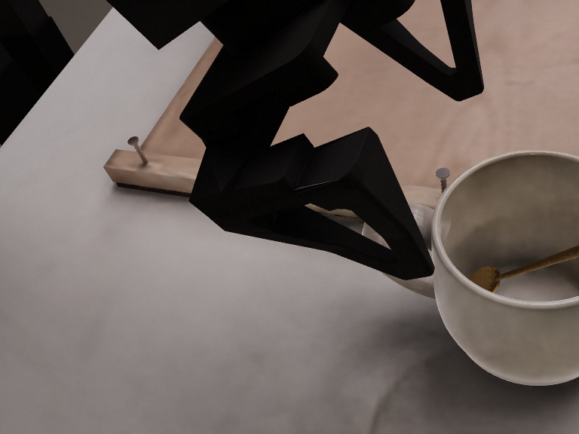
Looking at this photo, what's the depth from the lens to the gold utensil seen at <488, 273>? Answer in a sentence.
The depth is 33.6 cm.
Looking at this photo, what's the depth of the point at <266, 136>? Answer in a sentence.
The depth is 23.2 cm.
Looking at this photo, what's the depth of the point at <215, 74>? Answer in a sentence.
The depth is 23.2 cm.
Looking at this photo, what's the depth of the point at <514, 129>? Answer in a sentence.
The depth is 41.4 cm.
